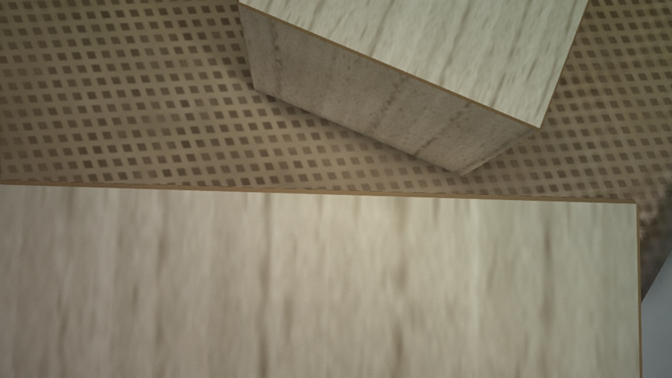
In this image, the depth of the point at <194, 47> is roughly 26.8 centimetres.
Of the point at <296, 102> and the point at <582, 266>, nearest the camera position is the point at <582, 266>.
Looking at the point at <459, 340> and the point at <233, 163>, the camera sits closer to the point at <459, 340>.
